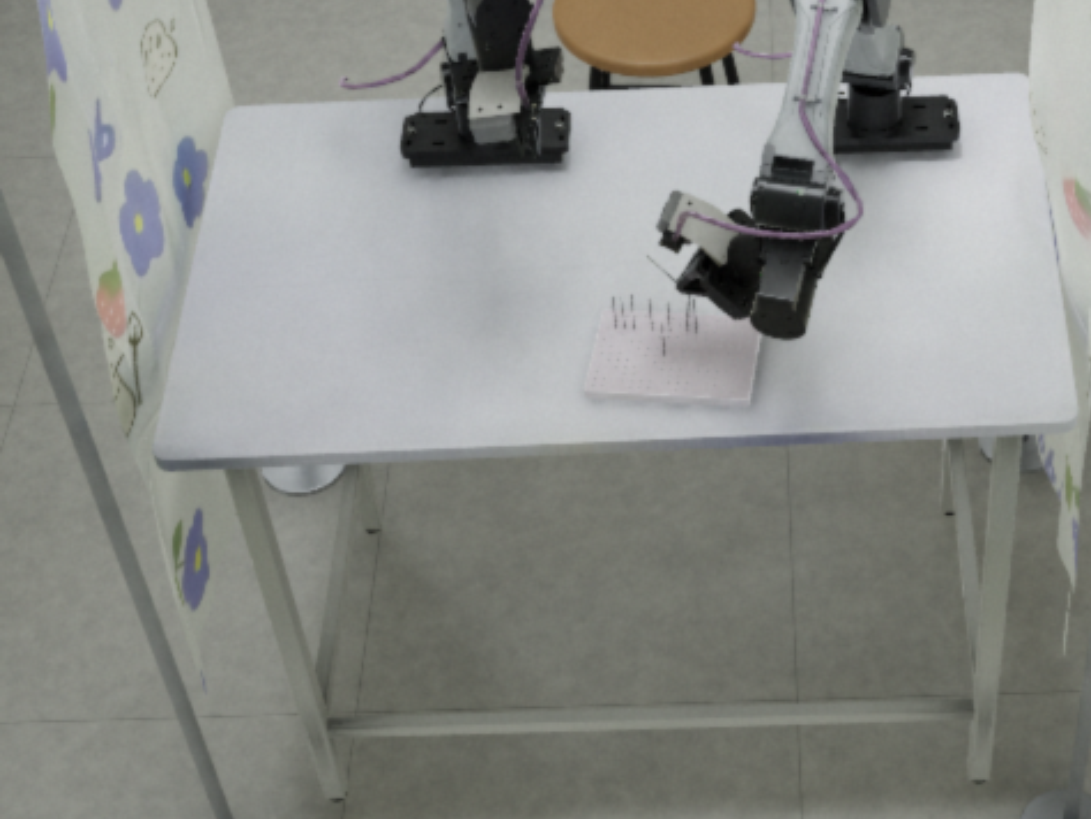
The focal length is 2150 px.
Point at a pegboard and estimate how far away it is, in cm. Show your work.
Position in the image: (700, 369)
Edge pixels: (594, 353), (756, 362)
Apparent span = √((756 - 594)² + (362 - 353)²) = 162 px
Actual span ≈ 17.7 cm
Distance = focal length × actual span / apparent span = 2150 × 17.7 / 162 = 234.9 cm
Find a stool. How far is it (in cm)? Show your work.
Position in the image: (689, 3)
Edge pixels: (552, 21), (754, 12)
Apparent span = √((754 - 552)² + (21 - 12)²) = 202 px
Actual span ≈ 30.4 cm
Distance = focal length × actual span / apparent span = 2150 × 30.4 / 202 = 323.6 cm
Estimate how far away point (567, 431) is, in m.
2.270
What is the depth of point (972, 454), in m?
3.219
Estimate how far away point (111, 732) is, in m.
2.921
